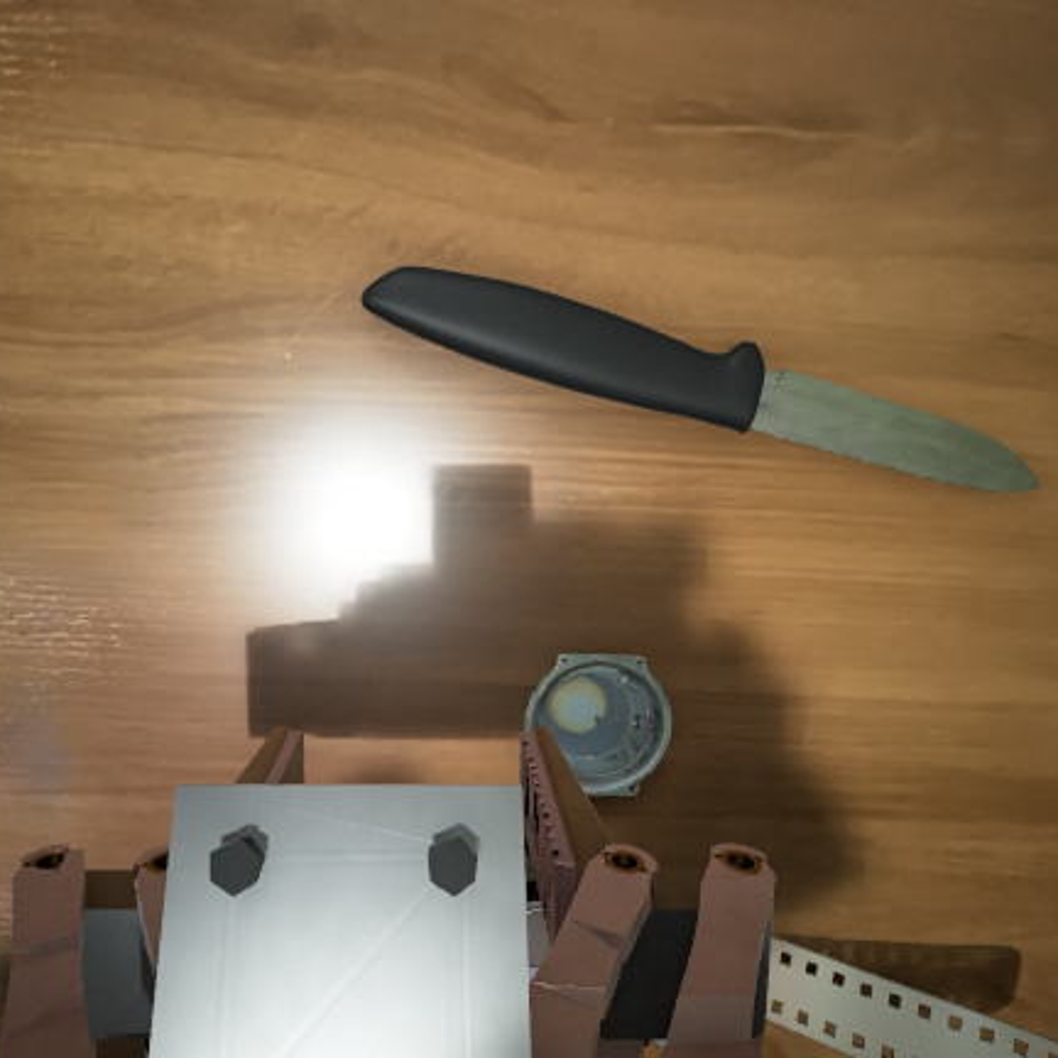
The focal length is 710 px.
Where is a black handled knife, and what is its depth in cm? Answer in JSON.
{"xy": [478, 326], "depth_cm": 19.0}
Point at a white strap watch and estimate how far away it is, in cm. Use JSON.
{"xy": [841, 1000], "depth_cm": 21.4}
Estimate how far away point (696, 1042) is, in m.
0.082
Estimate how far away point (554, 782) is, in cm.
14.8
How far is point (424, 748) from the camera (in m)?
0.218
